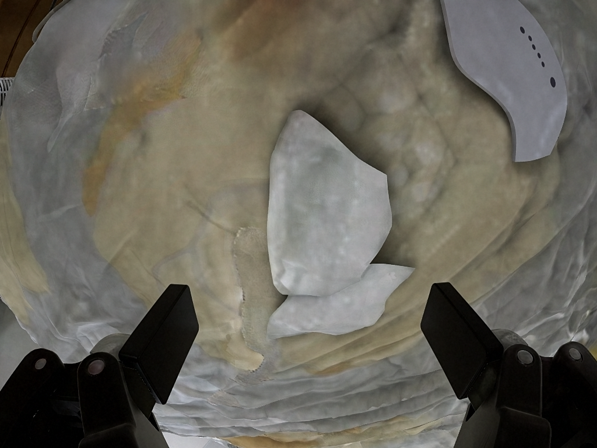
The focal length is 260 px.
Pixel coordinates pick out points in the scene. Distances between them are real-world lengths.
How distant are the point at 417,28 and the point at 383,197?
11.9 cm

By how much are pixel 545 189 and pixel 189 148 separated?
318 mm

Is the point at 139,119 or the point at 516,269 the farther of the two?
the point at 516,269

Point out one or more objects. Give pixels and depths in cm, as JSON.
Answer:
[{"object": "flat curved plate", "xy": [538, 92], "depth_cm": 12.2}, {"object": "white napkin", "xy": [320, 253], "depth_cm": 15.7}]

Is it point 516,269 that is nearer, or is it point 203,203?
point 203,203

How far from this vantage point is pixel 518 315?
0.23 m

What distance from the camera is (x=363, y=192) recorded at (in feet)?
0.49

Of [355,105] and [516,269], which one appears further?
[516,269]

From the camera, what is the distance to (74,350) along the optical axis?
26.5cm

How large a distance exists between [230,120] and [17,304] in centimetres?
49.1

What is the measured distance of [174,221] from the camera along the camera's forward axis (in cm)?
17.9

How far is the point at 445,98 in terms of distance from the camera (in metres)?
0.15

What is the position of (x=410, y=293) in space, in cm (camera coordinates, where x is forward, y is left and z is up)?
(19.3, -9.2, -5.7)

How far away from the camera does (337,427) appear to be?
0.946ft

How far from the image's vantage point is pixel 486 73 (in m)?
0.12

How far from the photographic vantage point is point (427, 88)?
0.15 metres

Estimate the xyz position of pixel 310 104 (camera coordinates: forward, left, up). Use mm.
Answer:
(144, -7, 72)

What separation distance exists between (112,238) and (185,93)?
0.462ft
